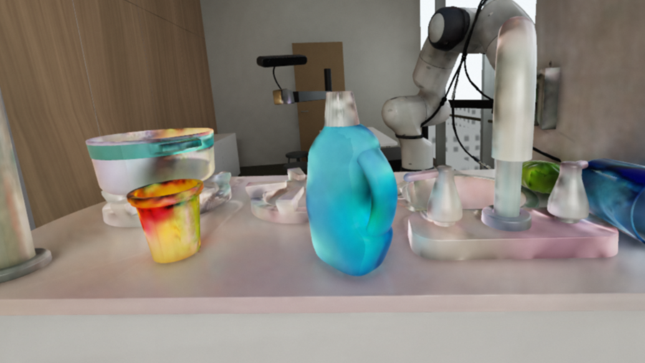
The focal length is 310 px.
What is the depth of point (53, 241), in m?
0.286
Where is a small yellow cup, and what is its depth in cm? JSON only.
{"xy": [174, 234], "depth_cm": 23.6}
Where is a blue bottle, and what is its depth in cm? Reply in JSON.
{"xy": [356, 226], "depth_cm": 20.0}
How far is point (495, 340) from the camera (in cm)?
19.4
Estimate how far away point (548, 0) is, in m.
0.393
